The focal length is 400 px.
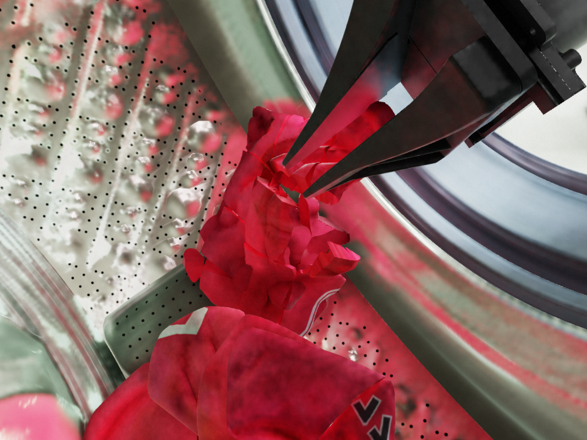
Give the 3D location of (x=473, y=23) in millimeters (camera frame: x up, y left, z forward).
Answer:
(60, -55, 123)

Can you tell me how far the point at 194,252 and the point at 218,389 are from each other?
0.139m

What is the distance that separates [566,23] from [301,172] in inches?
6.11

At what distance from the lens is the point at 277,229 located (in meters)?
0.270

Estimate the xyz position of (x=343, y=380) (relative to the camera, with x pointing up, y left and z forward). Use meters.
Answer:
(-0.065, -0.020, 0.161)

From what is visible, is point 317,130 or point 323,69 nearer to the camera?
point 317,130

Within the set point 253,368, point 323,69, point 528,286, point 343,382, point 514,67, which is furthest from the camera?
point 323,69

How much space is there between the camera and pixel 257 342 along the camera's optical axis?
18.9 centimetres

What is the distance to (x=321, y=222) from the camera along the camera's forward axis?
0.308 m

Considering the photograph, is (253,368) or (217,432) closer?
(253,368)

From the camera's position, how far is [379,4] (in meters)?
0.140

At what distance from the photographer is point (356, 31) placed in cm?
15.8

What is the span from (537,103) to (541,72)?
0.41 inches

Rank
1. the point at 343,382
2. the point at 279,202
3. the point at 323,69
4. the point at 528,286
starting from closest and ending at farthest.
the point at 343,382 < the point at 528,286 < the point at 279,202 < the point at 323,69

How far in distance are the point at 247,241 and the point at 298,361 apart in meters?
0.137

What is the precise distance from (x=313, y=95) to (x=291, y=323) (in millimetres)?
182

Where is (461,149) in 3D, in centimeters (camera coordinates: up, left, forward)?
(5.2, -12.4, 29.5)

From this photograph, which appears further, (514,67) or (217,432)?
(217,432)

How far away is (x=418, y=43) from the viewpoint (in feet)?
0.552

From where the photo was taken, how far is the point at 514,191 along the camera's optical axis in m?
0.265

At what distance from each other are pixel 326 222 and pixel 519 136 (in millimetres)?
497

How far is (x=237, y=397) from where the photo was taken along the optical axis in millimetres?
174

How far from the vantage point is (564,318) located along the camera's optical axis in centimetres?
20.1
